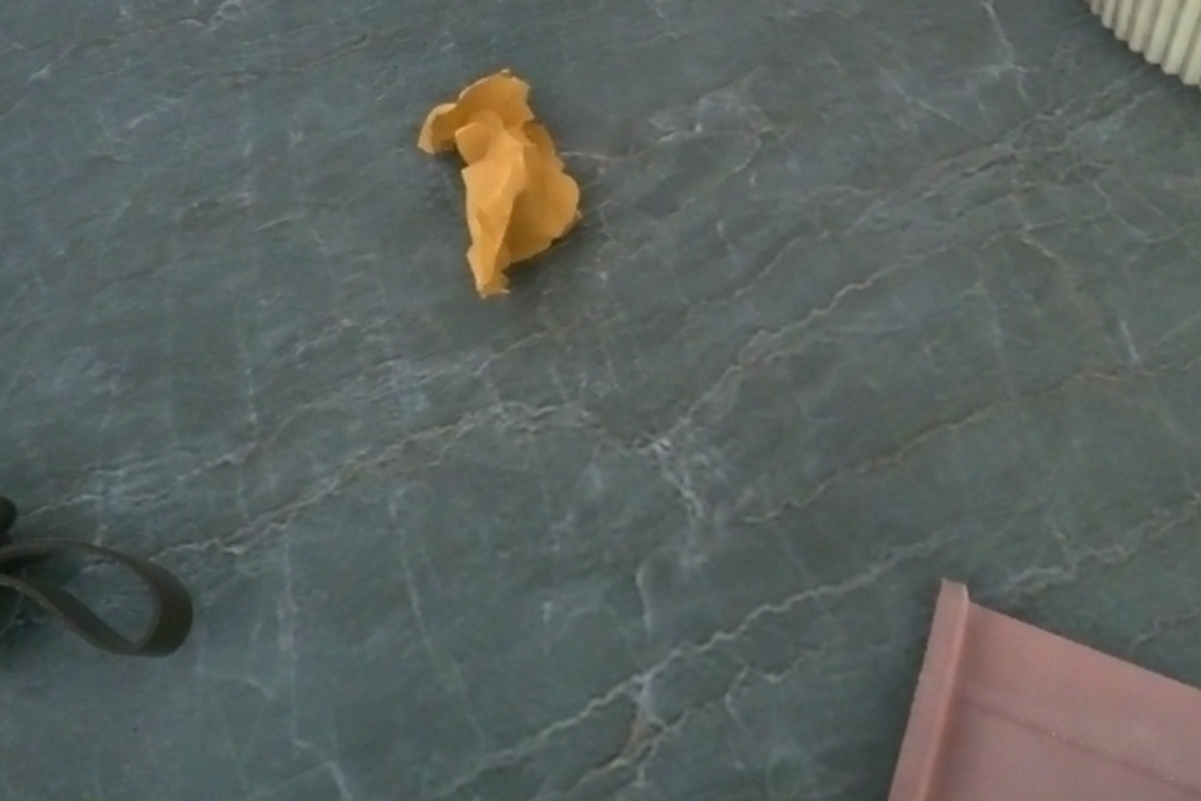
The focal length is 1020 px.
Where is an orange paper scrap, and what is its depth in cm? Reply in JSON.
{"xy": [503, 204], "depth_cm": 20.5}
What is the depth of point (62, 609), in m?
0.176
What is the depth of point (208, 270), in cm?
23.3
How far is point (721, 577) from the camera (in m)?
0.186
